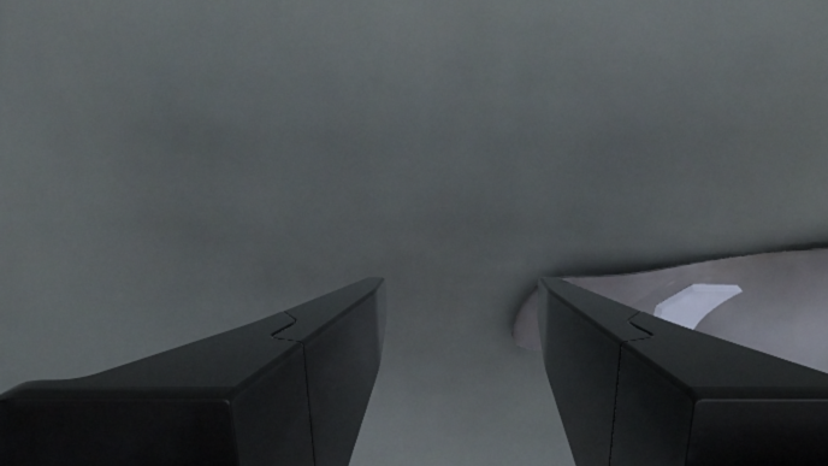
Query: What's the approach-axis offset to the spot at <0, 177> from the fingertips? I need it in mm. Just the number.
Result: 38
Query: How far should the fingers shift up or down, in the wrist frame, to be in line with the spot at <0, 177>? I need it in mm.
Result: up 13
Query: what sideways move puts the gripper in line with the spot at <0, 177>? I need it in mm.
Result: left 127
